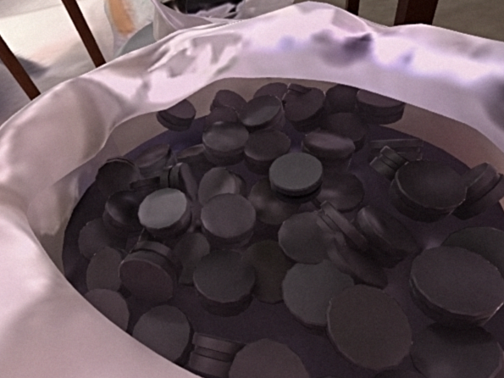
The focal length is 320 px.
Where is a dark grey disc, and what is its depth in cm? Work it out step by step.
Position in the image: (292, 186)
Edges: (269, 178), (322, 178)
Size in the image = 322 - 269 = 53 px
True size ≈ 3.3 cm
Depth = focal length × true size / size in the image = 320 × 3.3 / 53 = 19.9 cm
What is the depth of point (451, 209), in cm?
17.7
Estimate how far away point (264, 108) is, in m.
0.256
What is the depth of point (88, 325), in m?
0.115
